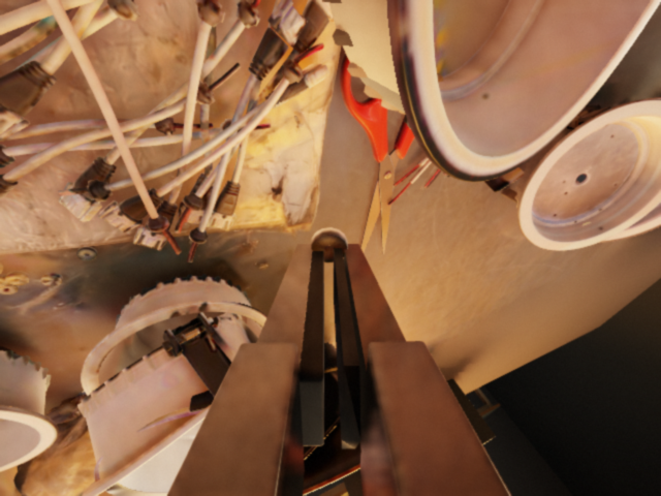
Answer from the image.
- Is the wire at (258,69) or the red handled scissors at (378,134) the nearer one? Use a full sentence.
- Of the wire at (258,69) and the red handled scissors at (378,134), the shallower in depth is the wire.
- Is the point at (64,13) or the white housing at (169,376) the nearer one? Use a full sentence.
- Of the point at (64,13) and the white housing at (169,376), the shallower in depth is the point at (64,13).
- Is the point at (343,472) or the point at (400,10) the nearer one? Use a full sentence.
- Of the point at (343,472) and the point at (400,10), the shallower in depth is the point at (400,10).
- Is the point at (156,308) or the point at (75,195) the nearer one? Use a full sentence.
- Of the point at (156,308) and the point at (75,195), the shallower in depth is the point at (75,195).
- Is the point at (208,357) or the point at (294,22) the nearer one? Use a full sentence.
- Of the point at (208,357) and the point at (294,22), the shallower in depth is the point at (294,22).
- Not the pixel distance, the real one: how far is the red handled scissors at (378,134) from the white housing at (169,376)? Use a full sentence.
- The 3D distance between the red handled scissors at (378,134) and the white housing at (169,376) comes to 191 mm.
- From the point at (343,472), how far is the wire at (258,69)? Use a full sentence.
- The distance separating the point at (343,472) and the wire at (258,69) is roughly 287 mm.
